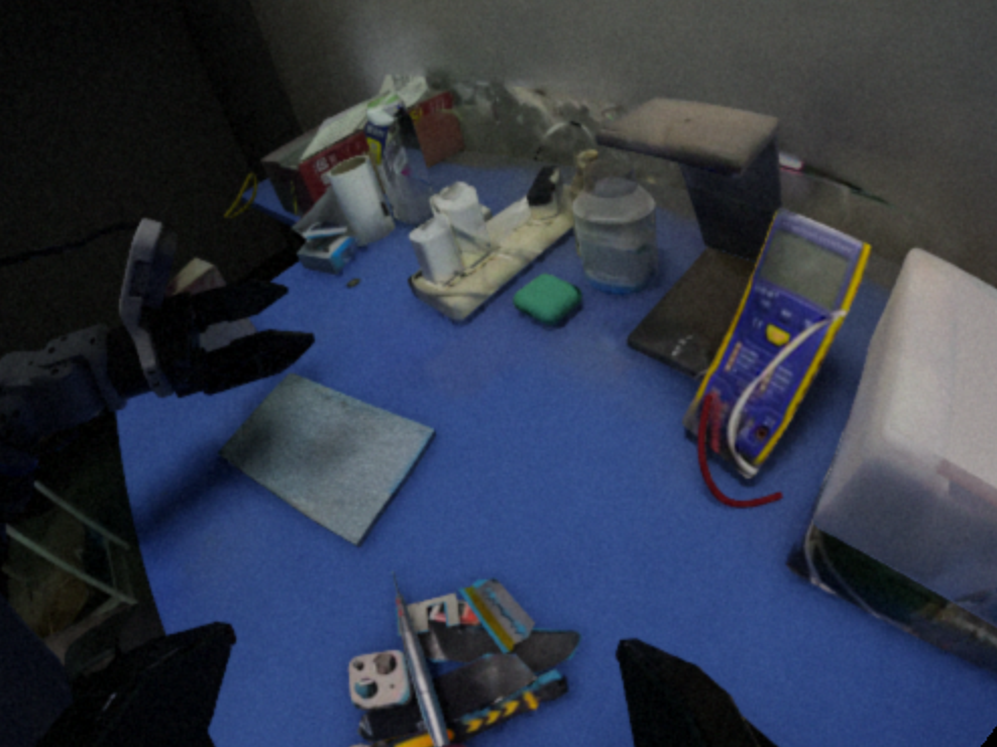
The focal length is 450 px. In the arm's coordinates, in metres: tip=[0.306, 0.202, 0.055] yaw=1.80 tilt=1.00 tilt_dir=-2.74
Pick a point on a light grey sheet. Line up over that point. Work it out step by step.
Light grey sheet: at (315, 429)
Spot straight below the gripper: (521, 688)
Offset right in the picture ≈ -0.155 m
Offset up in the picture ≈ 0.190 m
Picture right, in the arm's axes = (cos(yaw), sin(yaw)) = (cos(1.80), sin(1.80)) = (-0.227, 0.974)
Picture up, in the arm's axes = (-sin(yaw), cos(yaw)) = (-0.974, -0.227)
Move = offset right × picture right + offset up × picture up = -0.155 × (-0.227, 0.974) + 0.190 × (-0.974, -0.227) = (-0.150, -0.194) m
Goal = tip + move = (0.306, 0.202) + (-0.150, -0.194) = (0.156, 0.008) m
Distance to move = √((-0.150)² + (-0.194)²) = 0.245 m
Already lined up (within 0.02 m)? 0.245 ≥ 0.02, so no
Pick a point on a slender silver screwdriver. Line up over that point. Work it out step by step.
Slender silver screwdriver: at (436, 717)
Spot straight below the gripper: (521, 688)
Offset right in the picture ≈ -0.037 m
Offset up in the picture ≈ -0.015 m
Picture right, in the arm's axes = (cos(yaw), sin(yaw)) = (cos(1.80), sin(1.80)) = (-0.227, 0.974)
Picture up, in the arm's axes = (-sin(yaw), cos(yaw)) = (-0.974, -0.227)
Move = offset right × picture right + offset up × picture up = -0.037 × (-0.227, 0.974) + (-0.015) × (-0.974, -0.227) = (0.023, -0.033) m
Goal = tip + move = (0.306, 0.202) + (0.023, -0.033) = (0.329, 0.169) m
Distance to move = √(0.023² + (-0.033)²) = 0.040 m
Already lined up (within 0.02 m)? 0.040 ≥ 0.02, so no
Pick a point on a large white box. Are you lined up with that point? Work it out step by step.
Large white box: at (969, 412)
Spot straight below the gripper: (521, 688)
Offset right in the picture ≈ 0.194 m
Offset up in the picture ≈ 0.037 m
Picture right, in the arm's axes = (cos(yaw), sin(yaw)) = (cos(1.80), sin(1.80)) = (-0.227, 0.974)
Picture up, in the arm's axes = (-sin(yaw), cos(yaw)) = (-0.974, -0.227)
Move = offset right × picture right + offset up × picture up = 0.194 × (-0.227, 0.974) + 0.037 × (-0.974, -0.227) = (-0.080, 0.181) m
Goal = tip + move = (0.306, 0.202) + (-0.080, 0.181) = (0.226, 0.383) m
Distance to move = √((-0.080)² + 0.181²) = 0.198 m
Lined up (within 0.02 m)? 0.198 ≥ 0.02, so no
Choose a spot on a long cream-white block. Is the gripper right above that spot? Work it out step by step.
Long cream-white block: at (469, 247)
Spot straight below the gripper: (521, 688)
Offset right in the picture ≈ -0.017 m
Offset up in the picture ≈ 0.329 m
Picture right, in the arm's axes = (cos(yaw), sin(yaw)) = (cos(1.80), sin(1.80)) = (-0.227, 0.974)
Picture up, in the arm's axes = (-sin(yaw), cos(yaw)) = (-0.974, -0.227)
Move = offset right × picture right + offset up × picture up = -0.017 × (-0.227, 0.974) + 0.329 × (-0.974, -0.227) = (-0.317, -0.091) m
Goal = tip + move = (0.306, 0.202) + (-0.317, -0.091) = (-0.011, 0.111) m
Distance to move = √((-0.317)² + (-0.091)²) = 0.330 m
Lined up (within 0.02 m)? 0.330 ≥ 0.02, so no
